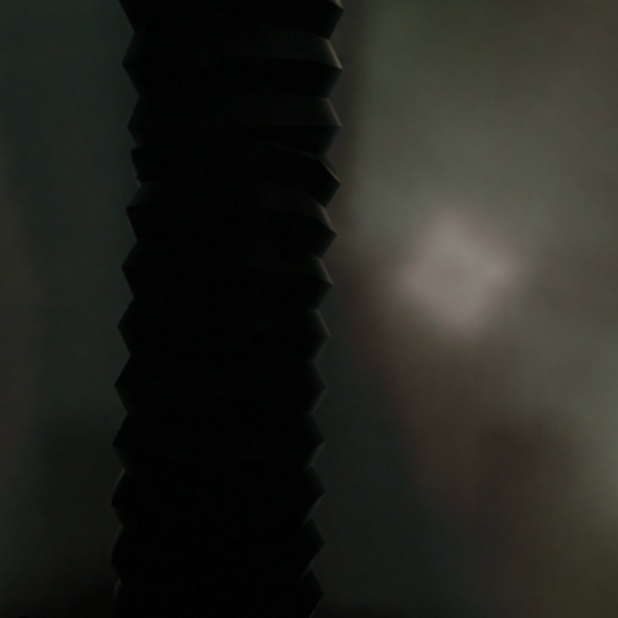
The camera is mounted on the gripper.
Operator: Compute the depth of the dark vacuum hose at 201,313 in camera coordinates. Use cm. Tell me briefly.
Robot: About 8.7 cm from the camera.
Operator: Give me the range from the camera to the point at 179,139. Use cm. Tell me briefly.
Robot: 8.9 cm from the camera.
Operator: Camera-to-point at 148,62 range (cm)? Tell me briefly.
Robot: Estimated at 8.8 cm.
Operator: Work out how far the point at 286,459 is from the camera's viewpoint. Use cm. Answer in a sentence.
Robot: That's 9.0 cm.
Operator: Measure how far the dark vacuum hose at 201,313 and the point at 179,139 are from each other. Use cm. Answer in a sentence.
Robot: I'd say 2.6 cm.
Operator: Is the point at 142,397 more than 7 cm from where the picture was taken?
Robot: Yes.
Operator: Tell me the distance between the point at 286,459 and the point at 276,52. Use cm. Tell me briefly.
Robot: 6.0 cm
